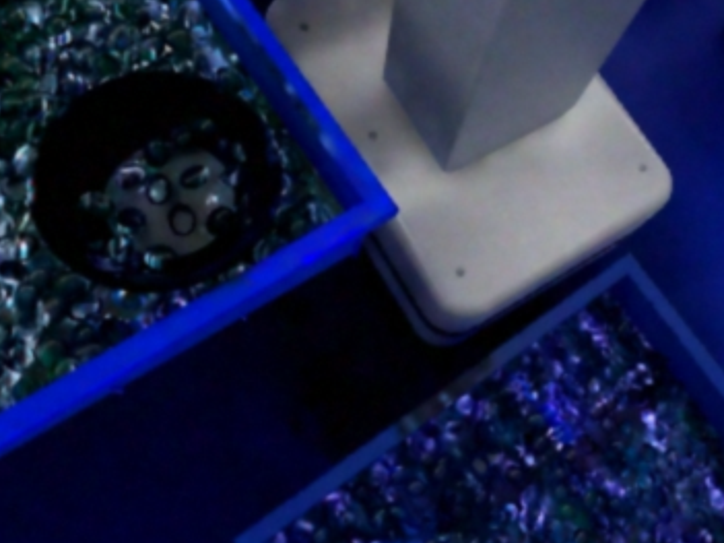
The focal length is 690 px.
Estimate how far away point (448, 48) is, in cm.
70.1
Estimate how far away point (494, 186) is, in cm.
91.3
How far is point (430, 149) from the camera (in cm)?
87.9
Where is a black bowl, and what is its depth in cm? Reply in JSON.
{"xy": [95, 254], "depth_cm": 56.8}
